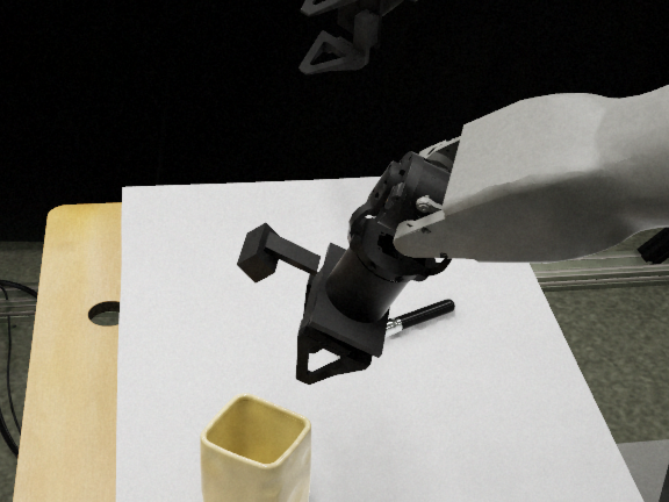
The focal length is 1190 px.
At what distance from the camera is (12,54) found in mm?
2247

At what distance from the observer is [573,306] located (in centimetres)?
244.7

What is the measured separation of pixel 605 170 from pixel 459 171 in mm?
116

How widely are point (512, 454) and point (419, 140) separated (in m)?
1.432

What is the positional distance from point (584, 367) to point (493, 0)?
73.1 centimetres

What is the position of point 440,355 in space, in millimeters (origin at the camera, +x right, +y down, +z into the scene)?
(117, 114, 1306)

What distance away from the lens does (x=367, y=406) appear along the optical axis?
123.1 centimetres

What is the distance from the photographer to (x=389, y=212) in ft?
2.970

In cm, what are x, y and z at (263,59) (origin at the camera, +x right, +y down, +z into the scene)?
(-14.3, -38.2, 236.8)

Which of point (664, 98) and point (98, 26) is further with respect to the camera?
point (98, 26)

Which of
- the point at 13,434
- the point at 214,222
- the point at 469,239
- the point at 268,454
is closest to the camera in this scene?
the point at 469,239

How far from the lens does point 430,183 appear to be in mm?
906

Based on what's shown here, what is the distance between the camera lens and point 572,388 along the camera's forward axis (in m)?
1.268

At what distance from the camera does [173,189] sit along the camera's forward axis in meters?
1.576

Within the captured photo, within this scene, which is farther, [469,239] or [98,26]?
[98,26]

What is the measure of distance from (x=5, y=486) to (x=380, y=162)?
106.3 cm

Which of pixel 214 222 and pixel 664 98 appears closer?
pixel 664 98

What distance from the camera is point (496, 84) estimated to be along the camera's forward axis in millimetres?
2457

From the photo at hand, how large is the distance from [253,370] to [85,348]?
202 mm

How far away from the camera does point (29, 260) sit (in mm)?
2507

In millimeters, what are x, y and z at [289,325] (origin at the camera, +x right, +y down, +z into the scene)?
(-51, 85, 1339)

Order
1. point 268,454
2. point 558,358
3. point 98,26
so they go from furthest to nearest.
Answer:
point 98,26, point 558,358, point 268,454

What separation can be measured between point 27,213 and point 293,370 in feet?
4.497
